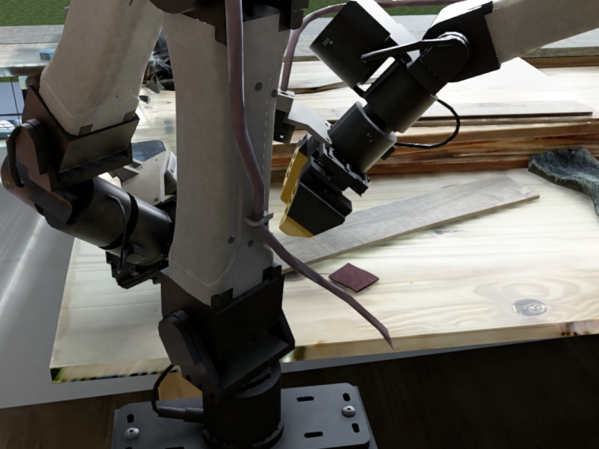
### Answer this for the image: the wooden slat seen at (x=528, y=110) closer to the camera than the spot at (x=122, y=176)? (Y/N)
N

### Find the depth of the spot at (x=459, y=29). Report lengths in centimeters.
61.6 centimeters

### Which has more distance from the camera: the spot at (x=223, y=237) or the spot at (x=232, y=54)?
the spot at (x=223, y=237)

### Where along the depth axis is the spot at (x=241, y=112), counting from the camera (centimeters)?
36.7 centimeters

